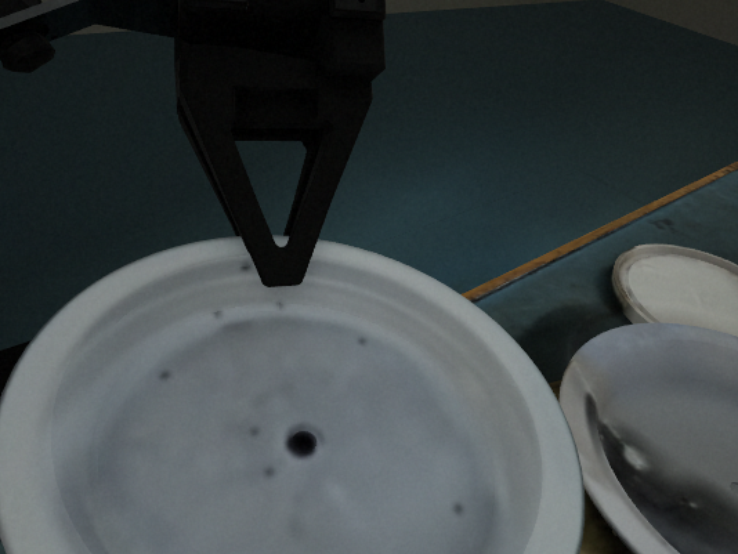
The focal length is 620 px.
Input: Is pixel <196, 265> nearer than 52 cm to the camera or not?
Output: yes
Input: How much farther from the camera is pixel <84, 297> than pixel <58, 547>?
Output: 5.8 cm.
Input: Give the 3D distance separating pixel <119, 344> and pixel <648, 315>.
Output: About 29.6 cm.
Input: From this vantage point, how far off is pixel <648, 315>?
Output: Its depth is about 36.6 cm.
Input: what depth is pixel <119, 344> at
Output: Pixel <119, 344> sits about 19.8 cm away.
